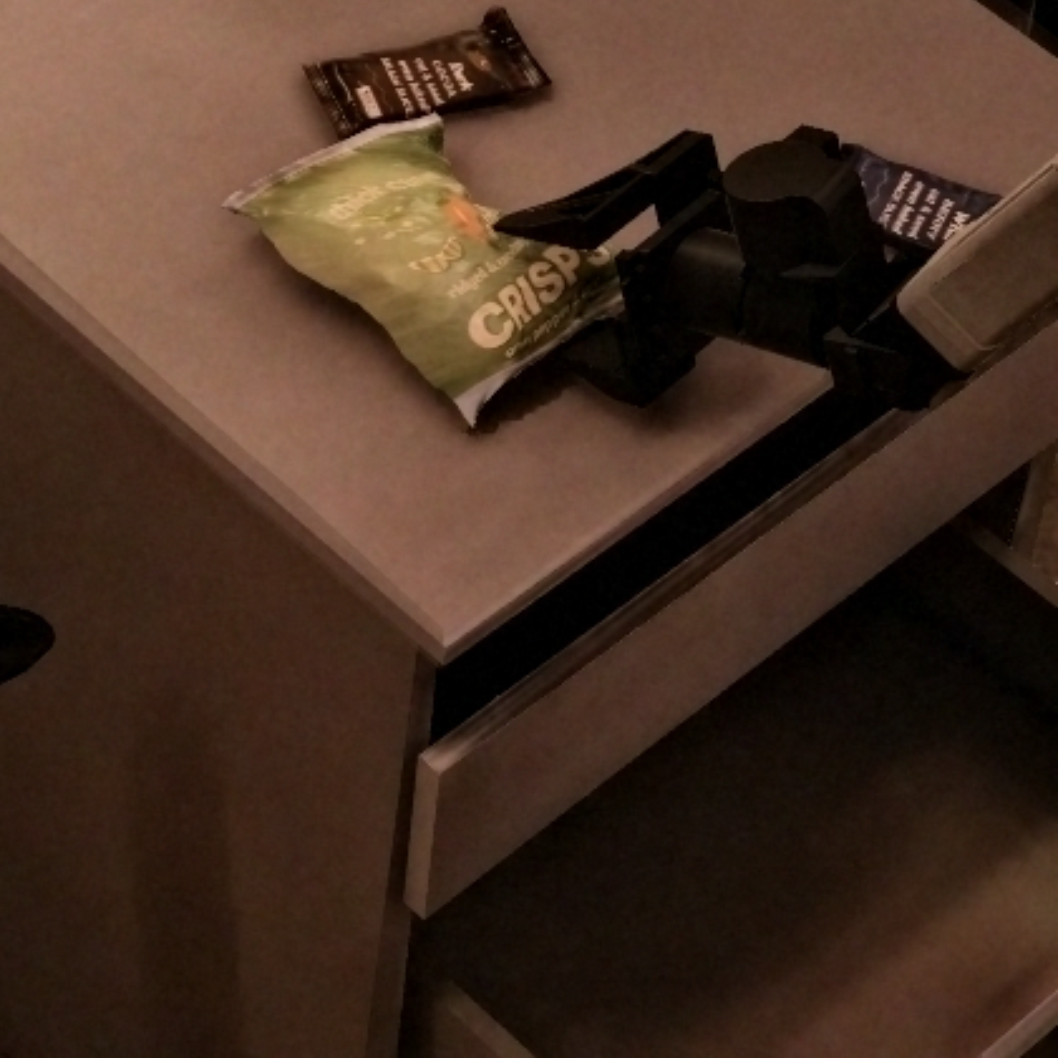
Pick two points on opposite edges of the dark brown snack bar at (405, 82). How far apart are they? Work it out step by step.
True size ~ 13.5 cm
Endpoints: (322, 108), (526, 46)
Size in pixels = sqrt((526 - 322)**2 + (108 - 46)**2) = 213 px
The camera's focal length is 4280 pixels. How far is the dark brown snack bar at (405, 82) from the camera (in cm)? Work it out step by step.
Depth = focal length * true size / size in pixels = 4280 * 13.5 / 213 = 271.3 cm
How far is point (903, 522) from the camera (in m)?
2.674
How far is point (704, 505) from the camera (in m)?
2.698
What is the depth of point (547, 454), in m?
2.412
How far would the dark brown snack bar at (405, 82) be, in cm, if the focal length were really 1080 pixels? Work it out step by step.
Depth = focal length * true size / size in pixels = 1080 * 13.5 / 213 = 68.5 cm
